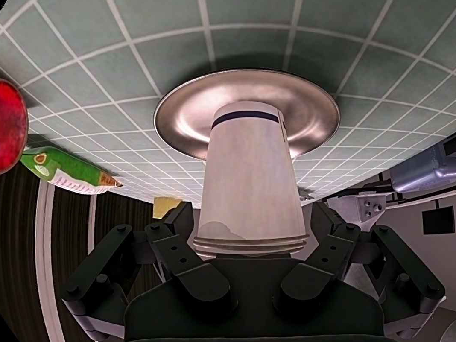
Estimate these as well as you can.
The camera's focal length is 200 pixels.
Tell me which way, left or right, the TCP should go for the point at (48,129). Left.
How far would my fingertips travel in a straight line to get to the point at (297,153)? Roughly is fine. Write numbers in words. Three inches.
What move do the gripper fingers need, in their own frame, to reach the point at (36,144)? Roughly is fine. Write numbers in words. Left by twelve inches; up by two inches; forward by one inch.
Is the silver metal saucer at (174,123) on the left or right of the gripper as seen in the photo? Left.
